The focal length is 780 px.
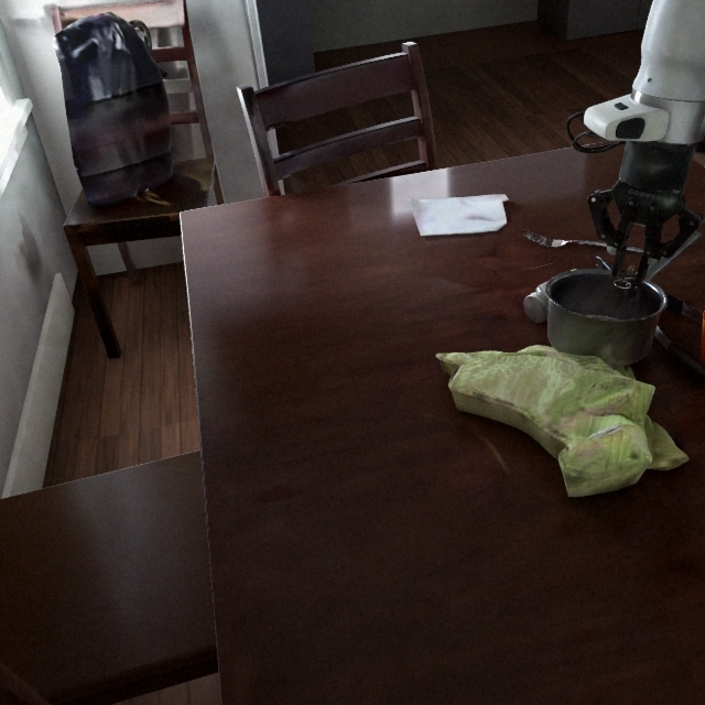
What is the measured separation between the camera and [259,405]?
3.400ft

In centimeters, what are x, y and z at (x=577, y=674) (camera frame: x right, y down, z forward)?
(20.1, 28.8, 69.6)

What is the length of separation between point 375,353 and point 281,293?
0.760 feet

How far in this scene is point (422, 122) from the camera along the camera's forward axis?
168.8 centimetres

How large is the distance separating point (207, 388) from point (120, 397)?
4.351 ft

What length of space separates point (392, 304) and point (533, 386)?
329mm

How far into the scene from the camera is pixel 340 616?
2.513 ft

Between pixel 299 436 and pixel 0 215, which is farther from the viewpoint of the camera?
pixel 0 215

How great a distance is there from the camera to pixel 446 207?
1.448 m

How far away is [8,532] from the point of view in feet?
4.214

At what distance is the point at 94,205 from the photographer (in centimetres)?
226.9

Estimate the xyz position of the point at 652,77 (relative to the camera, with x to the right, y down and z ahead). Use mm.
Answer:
(323, -296, 839)

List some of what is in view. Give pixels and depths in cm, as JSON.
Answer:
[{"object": "napkin", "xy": [467, 210], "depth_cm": 142.9}, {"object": "chair", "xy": [195, 193], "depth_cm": 227.5}, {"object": "yellow green cloth", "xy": [613, 418], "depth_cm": 89.6}, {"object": "rucksack", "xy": [96, 74], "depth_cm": 207.3}, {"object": "utensil", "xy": [681, 354], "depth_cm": 101.0}]

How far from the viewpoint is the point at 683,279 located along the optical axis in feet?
3.905

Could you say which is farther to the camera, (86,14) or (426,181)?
(86,14)

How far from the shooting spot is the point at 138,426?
2193 millimetres

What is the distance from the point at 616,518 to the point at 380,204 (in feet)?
2.729

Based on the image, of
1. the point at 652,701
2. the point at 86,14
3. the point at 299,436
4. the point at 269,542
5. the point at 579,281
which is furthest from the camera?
the point at 86,14
